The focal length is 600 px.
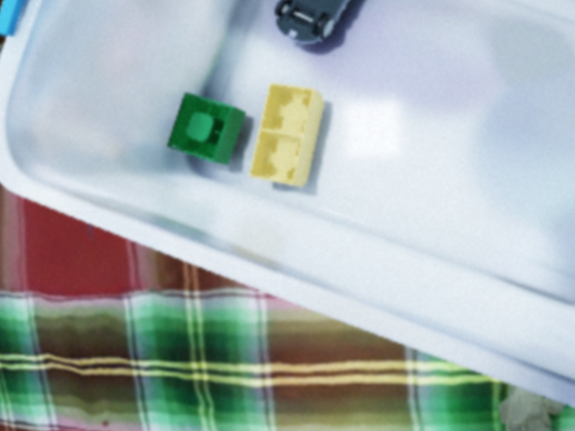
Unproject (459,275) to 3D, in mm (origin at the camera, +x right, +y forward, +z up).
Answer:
(69, 234, -24)

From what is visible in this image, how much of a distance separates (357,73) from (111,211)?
0.490 feet

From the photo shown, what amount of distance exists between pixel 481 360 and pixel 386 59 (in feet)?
0.575

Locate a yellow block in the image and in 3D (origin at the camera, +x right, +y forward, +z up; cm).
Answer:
(295, 150), at (0.3, 27.9, 3.0)

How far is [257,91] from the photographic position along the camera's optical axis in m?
0.296

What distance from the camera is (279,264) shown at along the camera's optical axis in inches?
6.52

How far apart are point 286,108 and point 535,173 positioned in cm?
11.9

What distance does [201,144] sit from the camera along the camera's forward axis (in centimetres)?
29.0

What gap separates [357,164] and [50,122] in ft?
0.455

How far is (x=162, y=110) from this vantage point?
0.282 m

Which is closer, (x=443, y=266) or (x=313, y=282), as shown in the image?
(x=313, y=282)

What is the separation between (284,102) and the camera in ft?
0.947

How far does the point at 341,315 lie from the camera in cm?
15.2

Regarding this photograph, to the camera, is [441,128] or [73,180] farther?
[441,128]

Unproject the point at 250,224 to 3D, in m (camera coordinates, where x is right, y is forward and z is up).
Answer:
(-0.013, 0.212, -0.003)

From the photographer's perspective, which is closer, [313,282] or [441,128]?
[313,282]

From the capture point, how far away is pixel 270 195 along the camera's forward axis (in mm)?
294

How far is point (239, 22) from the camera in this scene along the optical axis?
0.303 m

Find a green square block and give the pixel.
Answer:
[202,122]

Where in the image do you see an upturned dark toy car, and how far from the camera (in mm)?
(304, 10), 273 mm
